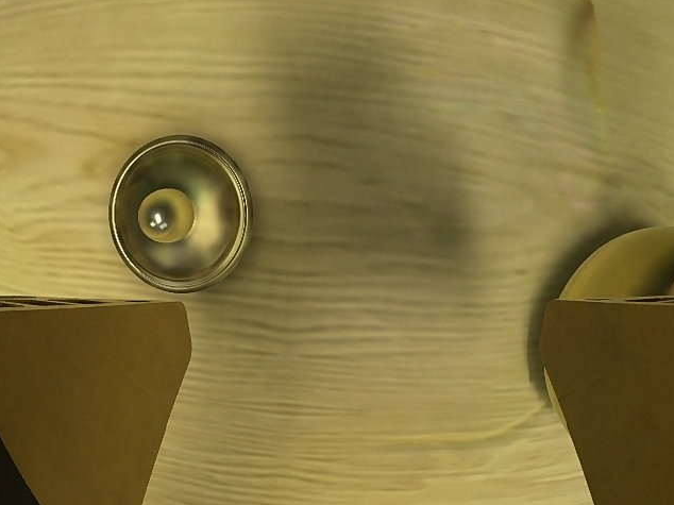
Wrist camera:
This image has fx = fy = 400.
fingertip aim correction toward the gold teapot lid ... 7.9 cm left and 2.2 cm up.
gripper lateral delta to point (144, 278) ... 10.7 cm left.
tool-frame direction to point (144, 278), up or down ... Down.
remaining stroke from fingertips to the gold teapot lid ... 9.4 cm.
